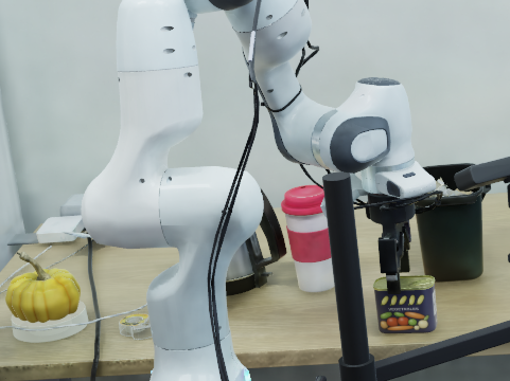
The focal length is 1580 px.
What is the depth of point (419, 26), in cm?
322.6
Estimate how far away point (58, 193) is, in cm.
342.7
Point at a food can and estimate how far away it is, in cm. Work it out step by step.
Position in the image: (410, 318)
Endpoints: (376, 305), (435, 303)
Size in the image = sqrt((435 - 376)^2 + (305 - 303)^2) = 59 px
True size: about 9.7 cm
Distance = focal length * true size / size in the image = 1580 * 9.7 / 59 = 259.8 cm
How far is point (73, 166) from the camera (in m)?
3.402
